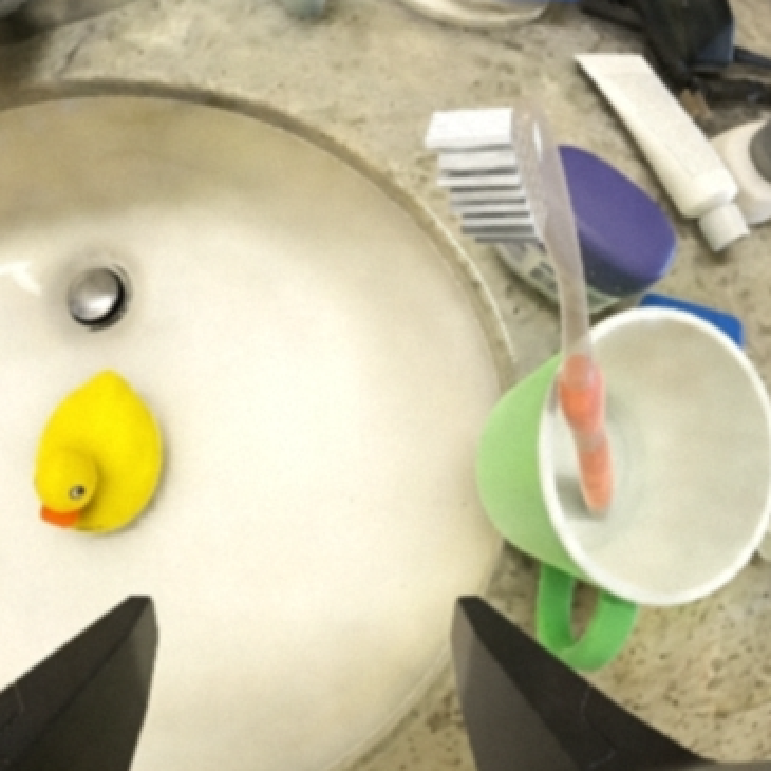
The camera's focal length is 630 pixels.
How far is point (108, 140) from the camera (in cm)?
31.4
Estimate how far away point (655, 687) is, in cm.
22.4
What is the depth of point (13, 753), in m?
0.063
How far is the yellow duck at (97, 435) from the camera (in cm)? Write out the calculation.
Actual span ≈ 8.5 cm
Endpoints: (97, 376), (97, 532)
Span in the image = 532 − 376 = 156 px
Distance = focal length × actual span ÷ span in the image = 630 × 8.5 ÷ 156 = 34.3 cm
